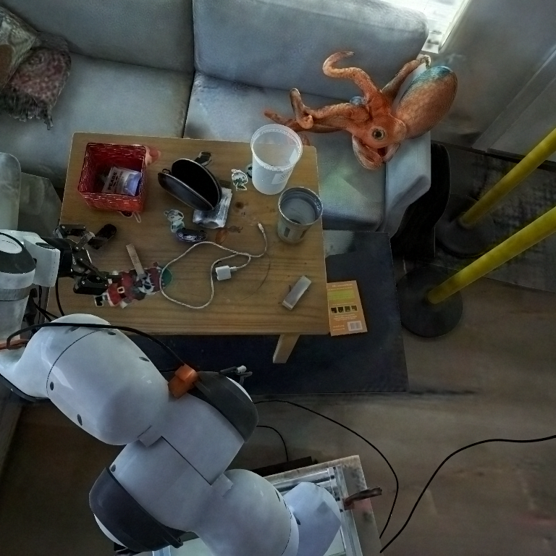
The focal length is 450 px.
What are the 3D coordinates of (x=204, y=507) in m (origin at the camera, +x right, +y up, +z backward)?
(-0.084, -0.262, -0.519)

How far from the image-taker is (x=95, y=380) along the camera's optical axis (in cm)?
48.3

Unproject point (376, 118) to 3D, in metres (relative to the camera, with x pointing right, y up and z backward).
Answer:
(0.373, 0.602, -1.714)

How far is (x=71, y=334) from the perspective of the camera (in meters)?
0.523

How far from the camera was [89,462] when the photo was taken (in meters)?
1.686

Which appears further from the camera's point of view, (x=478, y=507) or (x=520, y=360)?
(x=520, y=360)

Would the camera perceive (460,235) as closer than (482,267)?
No

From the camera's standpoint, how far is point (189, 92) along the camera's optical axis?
1.918 meters

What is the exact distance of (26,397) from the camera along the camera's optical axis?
0.584 meters

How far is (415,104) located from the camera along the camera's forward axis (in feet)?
5.532

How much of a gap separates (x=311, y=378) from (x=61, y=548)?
41.60 inches

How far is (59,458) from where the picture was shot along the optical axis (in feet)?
5.498

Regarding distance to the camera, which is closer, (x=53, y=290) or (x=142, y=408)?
(x=142, y=408)

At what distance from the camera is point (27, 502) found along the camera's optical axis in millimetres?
1611

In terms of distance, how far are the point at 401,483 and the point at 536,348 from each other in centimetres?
92.4

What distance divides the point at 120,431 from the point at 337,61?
5.295ft

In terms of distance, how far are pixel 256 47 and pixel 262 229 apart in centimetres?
104.2

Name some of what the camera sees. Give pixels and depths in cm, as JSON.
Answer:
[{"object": "barrier post", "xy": [417, 292], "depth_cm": 208.3}, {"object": "red basket", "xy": [119, 152], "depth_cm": 103.7}, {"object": "translucent plastic container", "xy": [276, 157], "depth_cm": 112.9}, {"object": "fringed cloth", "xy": [19, 100], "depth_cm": 170.4}]
